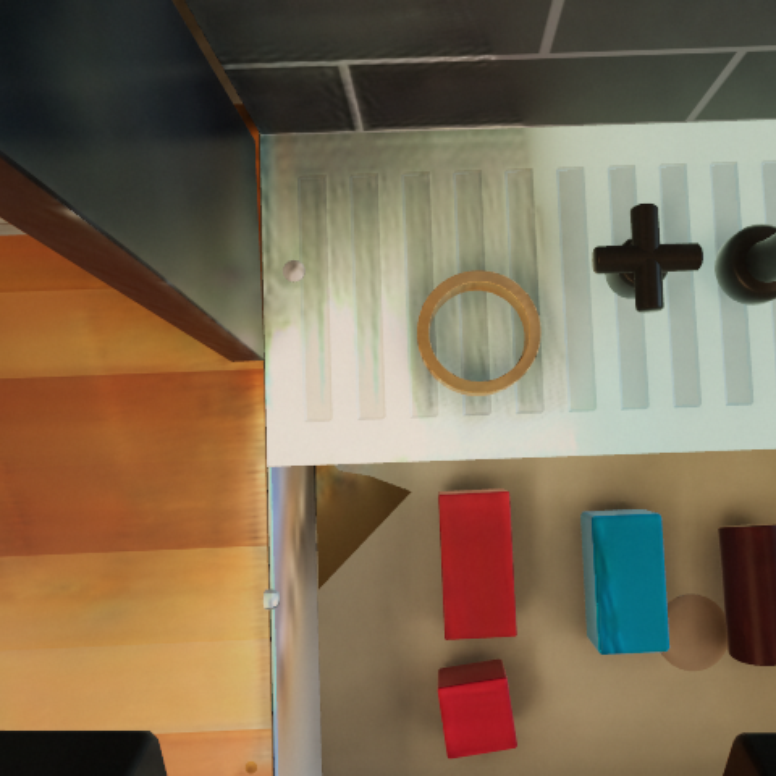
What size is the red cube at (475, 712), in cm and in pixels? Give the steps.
Physical span ≈ 3.8 cm
Edge pixels: (468, 663), (482, 752)
Span in the image = √((482 - 468)² + (752 - 663)²) = 90 px
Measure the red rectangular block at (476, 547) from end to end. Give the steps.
Physical span ≈ 6.1 cm
Edge pixels: (473, 489), (481, 638)
Span in the image = √((481 - 473)² + (638 - 489)²) = 149 px
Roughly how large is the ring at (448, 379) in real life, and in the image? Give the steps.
Physical span ≈ 4.1 cm
Edge pixels: (479, 270), (479, 396)
Span in the image = 396 - 270 = 126 px
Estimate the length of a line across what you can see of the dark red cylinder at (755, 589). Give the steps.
Physical span ≈ 5.8 cm
Edge pixels: (749, 525), (762, 665)
Span in the image = √((762 - 749)² + (665 - 525)²) = 141 px
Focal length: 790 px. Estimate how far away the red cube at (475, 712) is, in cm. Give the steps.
Distance from the camera = focal length · physical span / span in the image = 790 · 3.8 / 90 = 33.4 cm
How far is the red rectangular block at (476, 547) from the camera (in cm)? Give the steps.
Distance from the camera = focal length · physical span / span in the image = 790 · 6.1 / 149 = 32.3 cm
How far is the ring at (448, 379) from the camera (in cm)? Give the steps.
Distance from the camera = focal length · physical span / span in the image = 790 · 4.1 / 126 = 25.7 cm
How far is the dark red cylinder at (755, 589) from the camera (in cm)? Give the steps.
Distance from the camera = focal length · physical span / span in the image = 790 · 5.8 / 141 = 32.5 cm
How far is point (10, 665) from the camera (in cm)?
26.2
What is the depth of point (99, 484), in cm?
26.7
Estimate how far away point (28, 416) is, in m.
0.268
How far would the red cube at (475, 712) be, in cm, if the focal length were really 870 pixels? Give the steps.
Distance from the camera = focal length · physical span / span in the image = 870 · 3.8 / 90 = 36.7 cm
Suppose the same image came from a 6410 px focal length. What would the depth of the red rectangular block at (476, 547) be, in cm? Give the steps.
Distance from the camera = focal length · physical span / span in the image = 6410 · 6.1 / 149 = 262.4 cm
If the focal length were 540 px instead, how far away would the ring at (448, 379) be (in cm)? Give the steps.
Distance from the camera = focal length · physical span / span in the image = 540 · 4.1 / 126 = 17.6 cm
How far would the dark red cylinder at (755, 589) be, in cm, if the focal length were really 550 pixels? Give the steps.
Distance from the camera = focal length · physical span / span in the image = 550 · 5.8 / 141 = 22.6 cm
